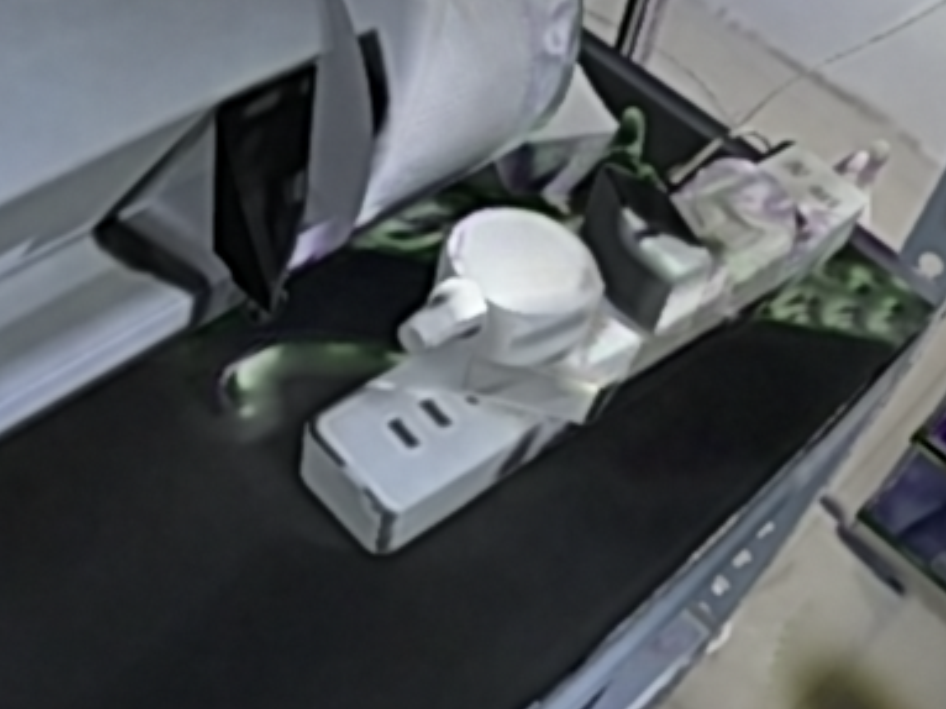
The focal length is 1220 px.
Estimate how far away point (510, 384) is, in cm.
41.3
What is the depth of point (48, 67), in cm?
31.8
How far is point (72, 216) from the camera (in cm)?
36.5
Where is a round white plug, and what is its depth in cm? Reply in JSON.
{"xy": [517, 287], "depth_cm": 38.7}
